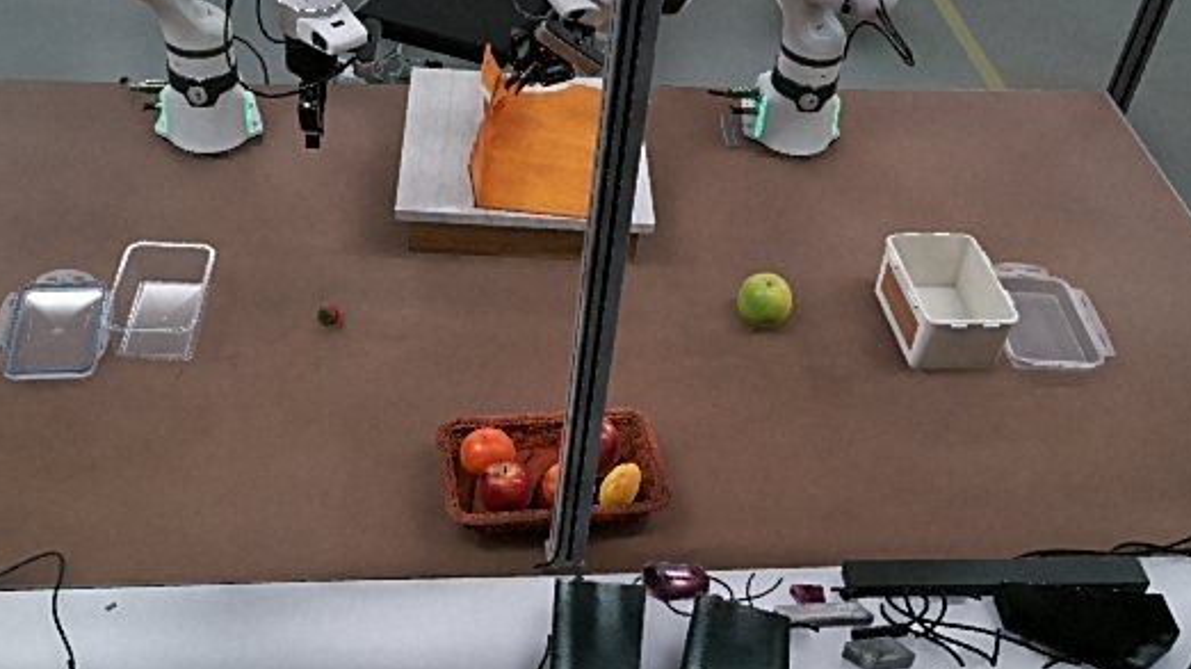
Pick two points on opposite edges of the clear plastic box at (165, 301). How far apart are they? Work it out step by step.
Real span ≈ 14.3 cm
Endpoints: (109, 297), (207, 305)
Span in pixels = √((207 - 109)² + (305 - 297)²) = 98 px
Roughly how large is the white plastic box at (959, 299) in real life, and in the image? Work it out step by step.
Real span ≈ 20.2 cm
Endpoints: (880, 302), (1010, 298)
Span in pixels = √((1010 - 880)² + (302 - 298)²) = 130 px
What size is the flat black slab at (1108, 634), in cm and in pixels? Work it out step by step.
Real span ≈ 21.1 cm
Endpoints: (1002, 625), (1177, 640)
Span in pixels = √((1177 - 1002)² + (640 - 625)²) = 176 px
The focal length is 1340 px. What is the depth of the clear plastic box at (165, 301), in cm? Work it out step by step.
Depth = focal length · real span / span in pixels = 1340 · 14.3 / 98 = 195.5 cm
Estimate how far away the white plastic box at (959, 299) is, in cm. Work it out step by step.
Depth = focal length · real span / span in pixels = 1340 · 20.2 / 130 = 208.2 cm
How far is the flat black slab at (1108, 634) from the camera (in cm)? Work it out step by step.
Depth = focal length · real span / span in pixels = 1340 · 21.1 / 176 = 160.6 cm
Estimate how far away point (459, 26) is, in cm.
332.6
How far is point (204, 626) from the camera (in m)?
1.622
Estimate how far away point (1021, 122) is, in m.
2.683
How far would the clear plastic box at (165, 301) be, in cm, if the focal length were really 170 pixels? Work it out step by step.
Depth = focal length · real span / span in pixels = 170 · 14.3 / 98 = 24.8 cm
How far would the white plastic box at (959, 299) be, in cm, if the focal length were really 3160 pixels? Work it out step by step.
Depth = focal length · real span / span in pixels = 3160 · 20.2 / 130 = 491.0 cm
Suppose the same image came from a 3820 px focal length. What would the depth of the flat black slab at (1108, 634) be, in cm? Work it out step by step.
Depth = focal length · real span / span in pixels = 3820 · 21.1 / 176 = 458.0 cm
